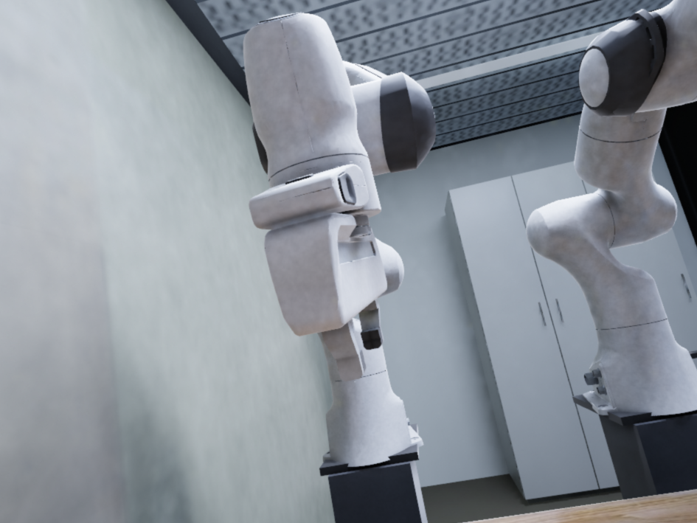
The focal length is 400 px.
What is the distance between the camera and the point at (78, 82)?
Answer: 0.956 m
What is the distance between the camera and the point at (261, 372)?
Answer: 1.546 m
Estimate, in the real 3D scene, the distance from the point at (78, 82) to the point at (639, 208).
Answer: 1.203 m
What depth would a depth sensor at the camera report for the point at (108, 125)?
Answer: 1.025 m
Which is at less depth: the point at (62, 364) or the point at (296, 359)?
Answer: the point at (62, 364)
